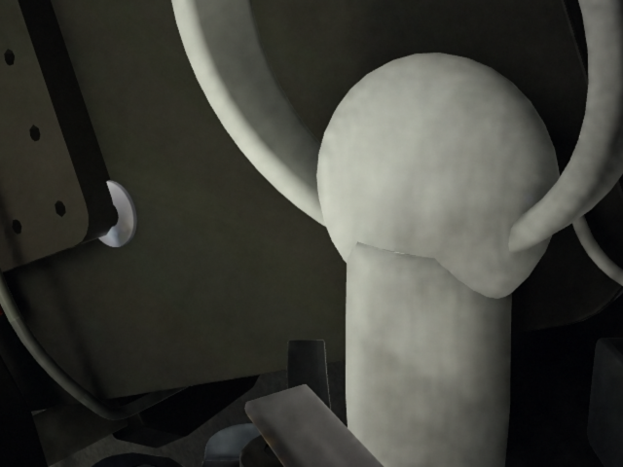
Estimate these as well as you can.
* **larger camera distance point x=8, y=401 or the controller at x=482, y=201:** point x=8, y=401
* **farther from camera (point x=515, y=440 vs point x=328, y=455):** point x=515, y=440
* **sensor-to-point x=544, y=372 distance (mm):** 1180
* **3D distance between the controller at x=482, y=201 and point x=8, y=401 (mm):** 209
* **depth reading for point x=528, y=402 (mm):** 1203
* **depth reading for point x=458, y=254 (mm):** 167
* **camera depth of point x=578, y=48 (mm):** 191
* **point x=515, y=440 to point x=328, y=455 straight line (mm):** 1184
